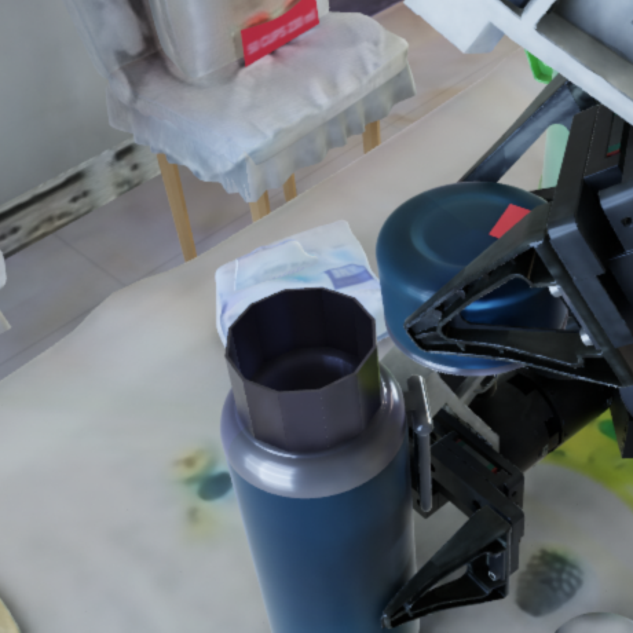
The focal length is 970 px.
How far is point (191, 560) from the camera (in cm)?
61.3
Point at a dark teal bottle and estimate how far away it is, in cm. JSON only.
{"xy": [332, 402], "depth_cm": 39.4}
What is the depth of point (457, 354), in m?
0.335
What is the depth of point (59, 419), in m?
0.705
